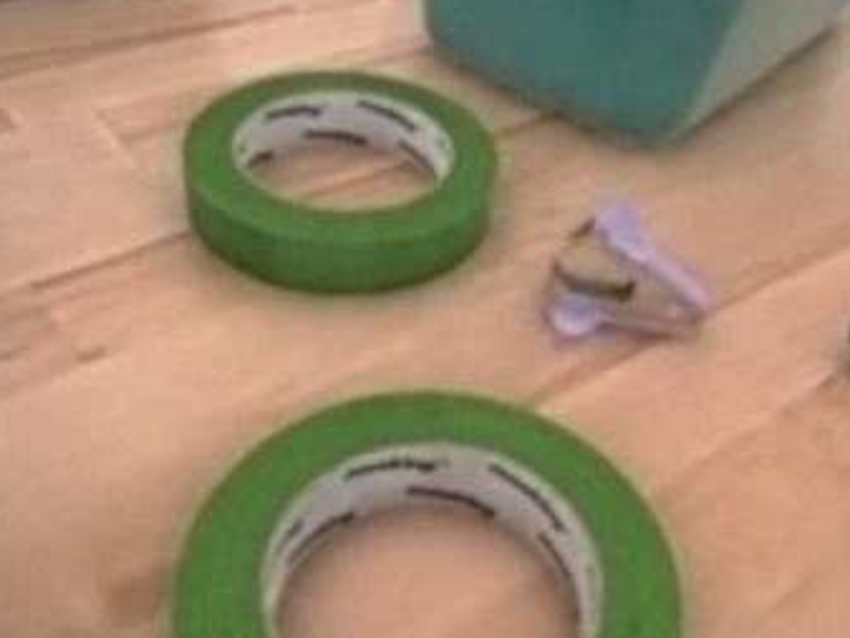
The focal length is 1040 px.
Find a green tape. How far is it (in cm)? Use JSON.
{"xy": [384, 104], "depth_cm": 43.0}
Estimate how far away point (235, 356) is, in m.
0.337
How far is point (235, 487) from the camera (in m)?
0.266
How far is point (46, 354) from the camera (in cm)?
32.7
